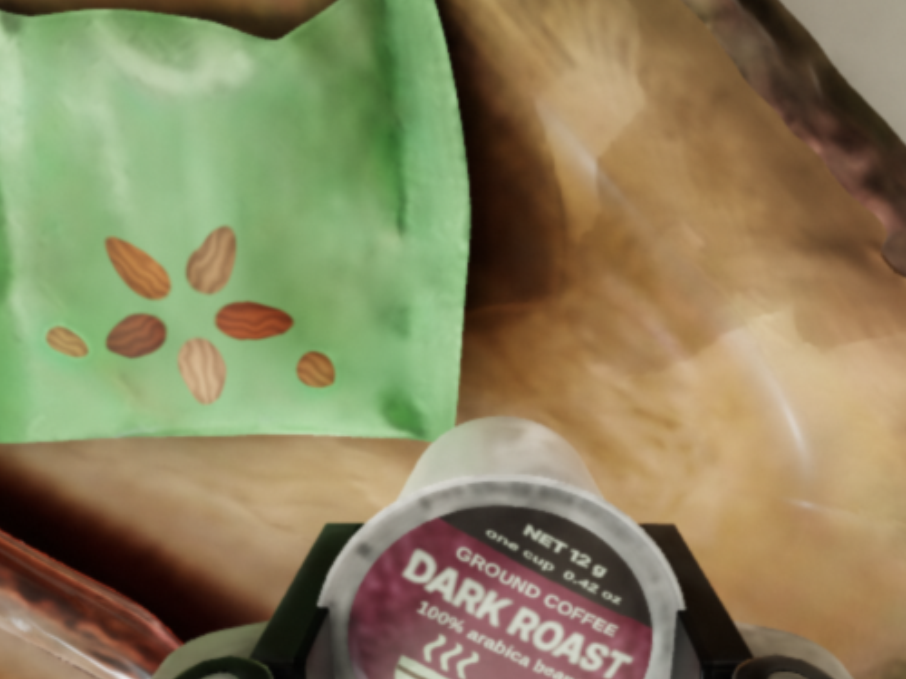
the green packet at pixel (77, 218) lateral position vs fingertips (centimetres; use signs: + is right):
-7.8
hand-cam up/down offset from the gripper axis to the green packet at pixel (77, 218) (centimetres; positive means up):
6.0
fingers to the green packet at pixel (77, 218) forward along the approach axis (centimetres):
2.2
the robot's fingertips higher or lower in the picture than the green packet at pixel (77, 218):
lower
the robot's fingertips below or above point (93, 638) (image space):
above
